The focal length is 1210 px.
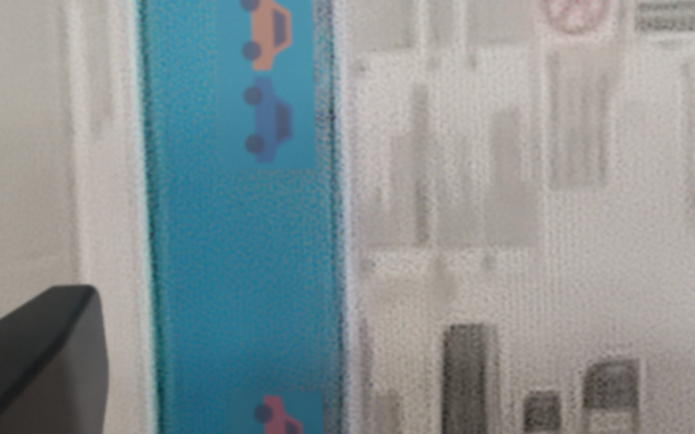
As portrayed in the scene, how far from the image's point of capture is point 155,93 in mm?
201

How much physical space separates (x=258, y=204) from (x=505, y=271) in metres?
0.043

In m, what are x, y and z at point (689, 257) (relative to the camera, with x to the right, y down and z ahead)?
(0.056, 0.007, 0.201)

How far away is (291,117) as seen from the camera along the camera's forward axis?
0.660ft

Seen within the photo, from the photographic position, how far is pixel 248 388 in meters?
0.206

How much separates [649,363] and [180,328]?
0.079 metres

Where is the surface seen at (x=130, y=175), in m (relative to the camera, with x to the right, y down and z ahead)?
(-0.036, -0.007, 0.203)

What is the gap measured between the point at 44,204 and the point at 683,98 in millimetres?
107

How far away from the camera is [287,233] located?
0.667 feet

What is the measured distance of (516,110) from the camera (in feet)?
0.654

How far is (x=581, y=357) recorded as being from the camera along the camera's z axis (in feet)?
0.666

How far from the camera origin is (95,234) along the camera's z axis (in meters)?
0.204

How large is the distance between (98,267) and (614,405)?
0.090 metres

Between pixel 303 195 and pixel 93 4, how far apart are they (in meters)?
0.047

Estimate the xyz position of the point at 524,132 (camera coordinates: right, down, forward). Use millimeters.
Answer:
(29, -14, 200)

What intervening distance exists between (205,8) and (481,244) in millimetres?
60

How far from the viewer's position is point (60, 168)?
0.663 feet

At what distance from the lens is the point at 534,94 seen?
7.83 inches
